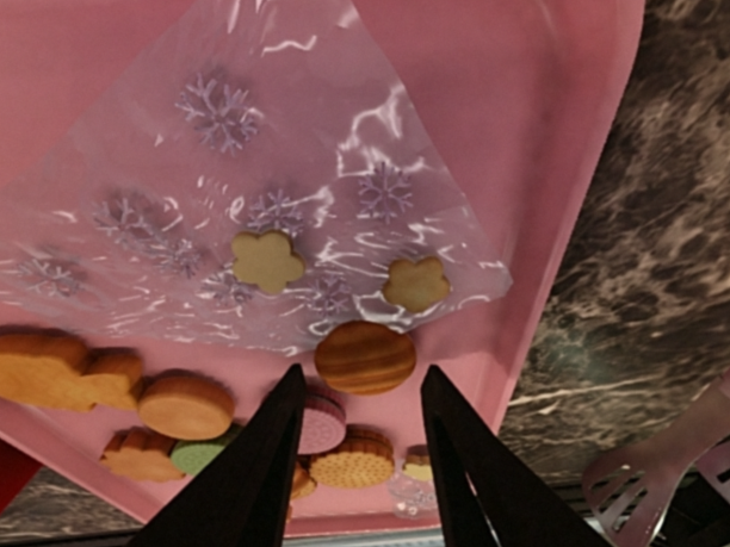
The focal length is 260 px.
* **the small flower shaped cookie at (406, 278) depth estimate:** 0.080m
* **the clear wrapper at (259, 172) camera depth:** 0.064m
* **the clear wrapper at (259, 172) → the fish shaped cookie at (42, 366) length:** 0.108m
